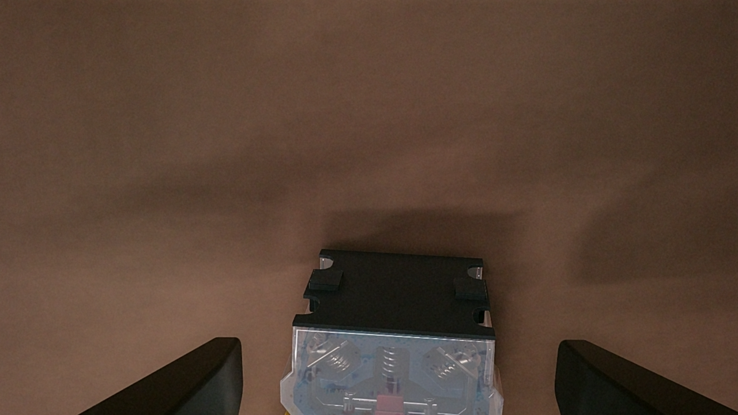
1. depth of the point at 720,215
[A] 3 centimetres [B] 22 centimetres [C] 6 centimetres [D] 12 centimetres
D
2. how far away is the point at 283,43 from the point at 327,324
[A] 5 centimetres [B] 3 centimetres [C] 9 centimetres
A
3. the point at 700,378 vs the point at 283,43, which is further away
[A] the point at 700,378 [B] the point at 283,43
A
